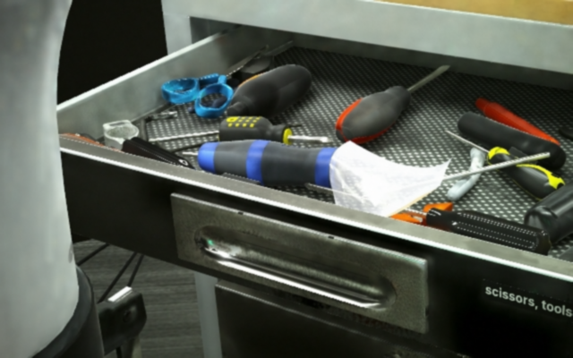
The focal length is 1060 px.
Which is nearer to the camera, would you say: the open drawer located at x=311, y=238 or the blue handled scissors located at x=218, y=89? open drawer
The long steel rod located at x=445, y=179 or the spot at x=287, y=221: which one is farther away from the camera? long steel rod located at x=445, y=179
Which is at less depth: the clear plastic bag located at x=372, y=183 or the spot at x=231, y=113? clear plastic bag located at x=372, y=183
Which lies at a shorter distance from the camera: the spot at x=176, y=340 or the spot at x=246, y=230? spot at x=246, y=230
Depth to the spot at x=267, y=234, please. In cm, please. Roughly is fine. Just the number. 69
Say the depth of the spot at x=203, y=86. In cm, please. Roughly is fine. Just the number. 102
